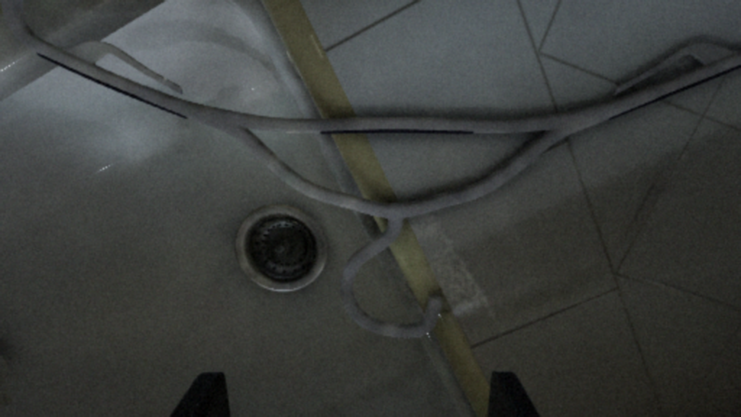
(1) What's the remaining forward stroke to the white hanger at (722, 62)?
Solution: 98 mm
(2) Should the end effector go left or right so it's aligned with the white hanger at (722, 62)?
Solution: right
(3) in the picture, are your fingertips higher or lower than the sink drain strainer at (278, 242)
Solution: lower
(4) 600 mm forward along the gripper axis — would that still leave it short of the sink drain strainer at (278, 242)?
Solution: no
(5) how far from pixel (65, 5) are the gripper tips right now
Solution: 267 mm
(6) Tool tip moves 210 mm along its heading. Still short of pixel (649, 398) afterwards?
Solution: no
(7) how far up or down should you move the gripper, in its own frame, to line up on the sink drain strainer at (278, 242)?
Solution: 64 mm down
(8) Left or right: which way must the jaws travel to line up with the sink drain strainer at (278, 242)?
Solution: left
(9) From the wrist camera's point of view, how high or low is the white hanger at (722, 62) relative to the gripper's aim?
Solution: 117 mm up
